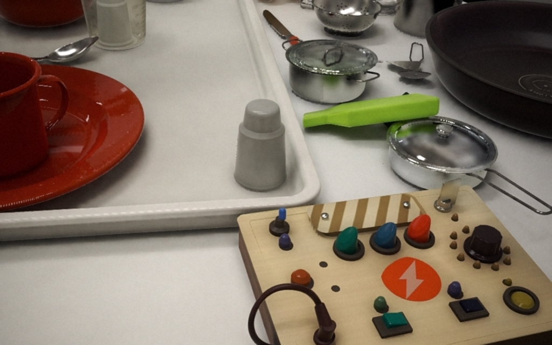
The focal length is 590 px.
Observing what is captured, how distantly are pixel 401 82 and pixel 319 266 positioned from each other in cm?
37.3

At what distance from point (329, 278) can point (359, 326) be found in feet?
0.141

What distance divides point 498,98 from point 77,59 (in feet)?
1.571

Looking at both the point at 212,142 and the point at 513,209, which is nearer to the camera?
the point at 513,209

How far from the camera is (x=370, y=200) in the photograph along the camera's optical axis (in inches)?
18.00

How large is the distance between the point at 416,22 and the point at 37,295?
62.1 centimetres

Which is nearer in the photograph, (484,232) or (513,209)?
(484,232)

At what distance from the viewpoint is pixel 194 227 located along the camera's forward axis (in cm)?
46.9

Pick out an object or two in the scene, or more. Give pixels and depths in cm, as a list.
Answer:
- small steel pan [412, 171]: 52.5 cm
- lidded steel cookware [451, 143]: 53.3 cm
- gray shaker bottle [263, 166]: 49.5 cm
- green bottle [395, 109]: 56.8 cm
- red handled spoon [64, 54]: 71.0 cm
- steel toy pot [322, 92]: 64.5 cm

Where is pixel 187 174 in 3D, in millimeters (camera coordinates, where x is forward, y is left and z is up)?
(524, 78, -2)

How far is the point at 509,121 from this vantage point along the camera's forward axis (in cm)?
61.1

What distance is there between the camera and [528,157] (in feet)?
1.920

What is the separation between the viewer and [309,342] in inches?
13.76

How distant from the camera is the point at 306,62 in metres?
0.648

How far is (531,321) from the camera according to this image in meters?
0.371

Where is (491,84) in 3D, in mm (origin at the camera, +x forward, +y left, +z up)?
(589, -214, 87)

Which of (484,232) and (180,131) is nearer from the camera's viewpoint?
(484,232)

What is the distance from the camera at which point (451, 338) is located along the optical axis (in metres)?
0.356
